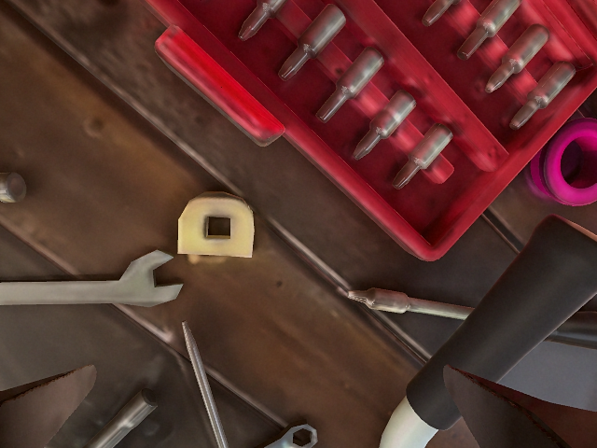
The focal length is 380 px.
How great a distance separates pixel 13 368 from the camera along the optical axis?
17.6cm

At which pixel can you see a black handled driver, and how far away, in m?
[381, 301], 0.184 m

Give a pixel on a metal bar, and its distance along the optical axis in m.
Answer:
[106,436], 0.176 m

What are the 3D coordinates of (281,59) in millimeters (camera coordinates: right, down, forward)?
(-7, -71, 163)

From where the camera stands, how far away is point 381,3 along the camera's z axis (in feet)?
0.541

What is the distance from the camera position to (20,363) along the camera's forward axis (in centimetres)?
17.6

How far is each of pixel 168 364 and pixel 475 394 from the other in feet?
0.496

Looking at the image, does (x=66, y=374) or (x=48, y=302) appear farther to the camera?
(x=48, y=302)

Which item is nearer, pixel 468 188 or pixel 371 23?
pixel 371 23

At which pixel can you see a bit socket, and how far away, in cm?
(520, 55), 16.6 cm

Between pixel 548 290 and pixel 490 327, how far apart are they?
0.087 feet

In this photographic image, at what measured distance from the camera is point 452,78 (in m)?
0.174

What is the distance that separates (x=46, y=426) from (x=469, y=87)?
0.195m

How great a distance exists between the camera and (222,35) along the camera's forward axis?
0.159 m

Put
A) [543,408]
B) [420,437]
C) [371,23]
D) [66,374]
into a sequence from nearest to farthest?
[543,408] → [66,374] → [371,23] → [420,437]

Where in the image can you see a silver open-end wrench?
(93, 291)

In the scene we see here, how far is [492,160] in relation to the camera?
17.3 centimetres

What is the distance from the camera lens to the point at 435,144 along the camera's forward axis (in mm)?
167

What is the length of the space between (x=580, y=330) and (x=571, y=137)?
98 millimetres

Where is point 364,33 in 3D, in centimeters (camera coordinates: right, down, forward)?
(2.8, -8.0, 15.8)

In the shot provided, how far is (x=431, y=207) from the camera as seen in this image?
18.2cm
